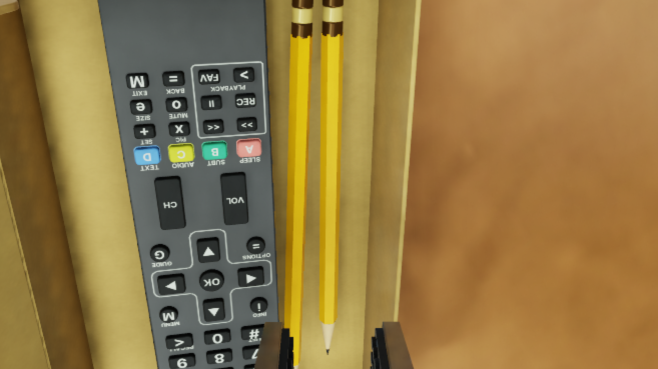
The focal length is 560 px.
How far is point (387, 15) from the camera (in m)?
0.186
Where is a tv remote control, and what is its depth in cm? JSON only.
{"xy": [221, 277], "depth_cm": 20.4}
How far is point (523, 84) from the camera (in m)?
0.220
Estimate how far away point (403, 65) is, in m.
0.173
